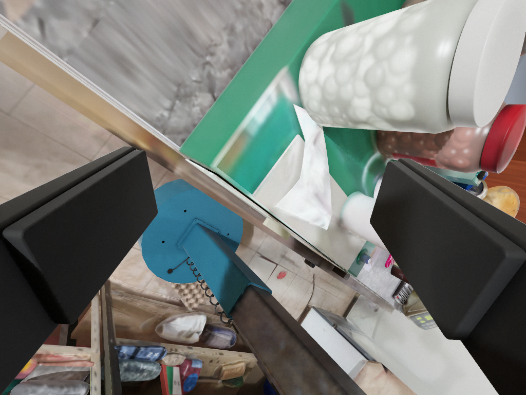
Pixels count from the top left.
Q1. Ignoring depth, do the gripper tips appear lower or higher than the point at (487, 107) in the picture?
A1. Lower.

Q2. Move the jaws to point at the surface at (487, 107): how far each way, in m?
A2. Right: 0.153 meters and up: 0.010 meters.

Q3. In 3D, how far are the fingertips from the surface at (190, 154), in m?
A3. 0.220 meters.

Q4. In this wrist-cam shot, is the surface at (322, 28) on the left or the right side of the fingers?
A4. Right.

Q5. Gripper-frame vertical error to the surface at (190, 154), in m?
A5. Down: 0.053 meters.

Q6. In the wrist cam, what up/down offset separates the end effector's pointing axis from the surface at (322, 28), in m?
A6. Up: 0.070 meters.

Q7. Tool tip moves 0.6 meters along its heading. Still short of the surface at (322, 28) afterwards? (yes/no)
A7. No.

